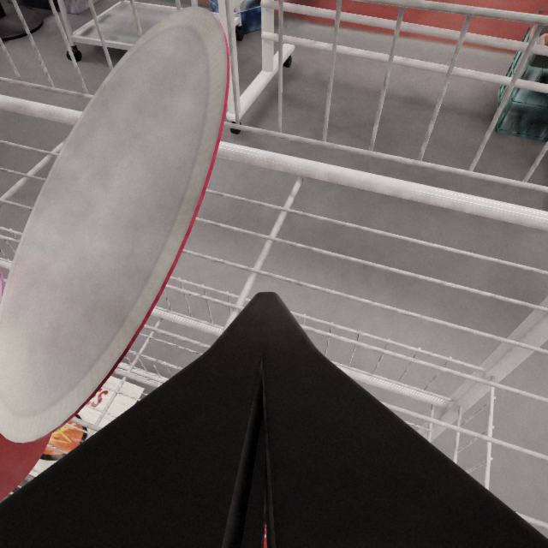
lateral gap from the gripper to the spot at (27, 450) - 8.5 centimeters left
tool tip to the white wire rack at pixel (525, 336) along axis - 15.3 centimeters
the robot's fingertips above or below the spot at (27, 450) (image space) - above
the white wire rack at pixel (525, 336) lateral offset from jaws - 18.2 centimeters right
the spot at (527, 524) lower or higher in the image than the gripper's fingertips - lower
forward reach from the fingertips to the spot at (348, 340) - 6.8 centimeters
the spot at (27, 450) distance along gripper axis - 1.7 centimeters
